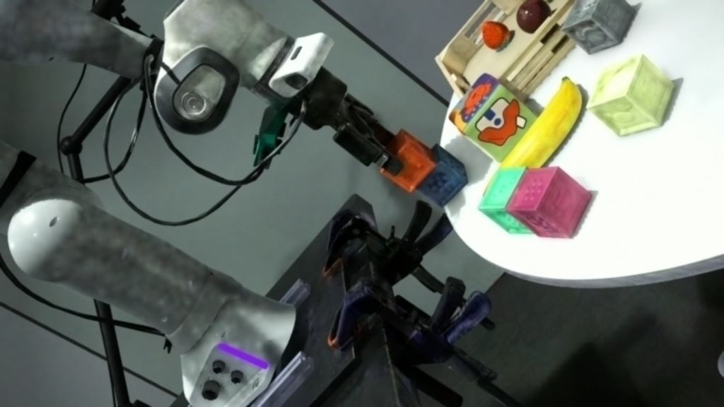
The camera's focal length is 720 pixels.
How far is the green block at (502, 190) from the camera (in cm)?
83.4
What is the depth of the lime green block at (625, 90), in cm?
77.4
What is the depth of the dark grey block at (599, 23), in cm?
92.4
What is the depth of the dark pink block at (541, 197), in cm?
74.0
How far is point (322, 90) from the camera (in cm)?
91.3
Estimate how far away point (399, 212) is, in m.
2.058
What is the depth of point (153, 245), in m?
0.959
